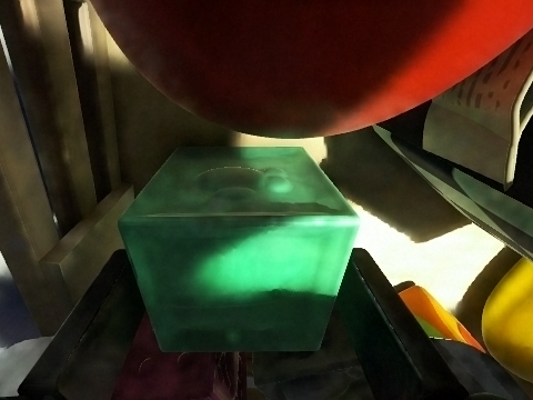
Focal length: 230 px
Measured along the approach axis, the fingertips are short of pixel x=117, y=239 by 0.5 inches.
Centering the tool tip on pixel x=117, y=239 calls for a sideways translation of 2.0 inches to the left.
